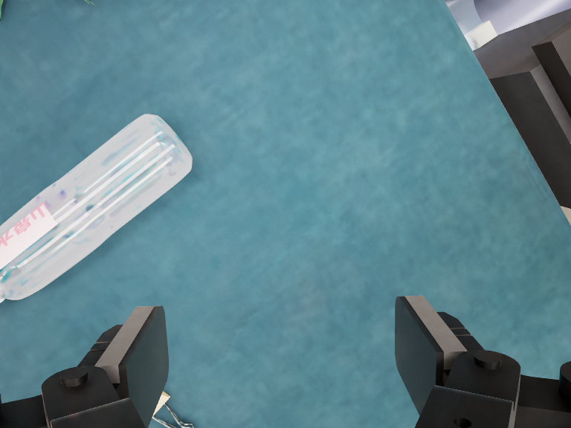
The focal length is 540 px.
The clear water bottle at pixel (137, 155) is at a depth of 13.8 inches.
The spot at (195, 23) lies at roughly 15.3 inches from the camera.
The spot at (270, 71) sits 15.6 inches from the camera.
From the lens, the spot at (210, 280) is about 16.6 inches away.
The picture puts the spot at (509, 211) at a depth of 16.7 inches.
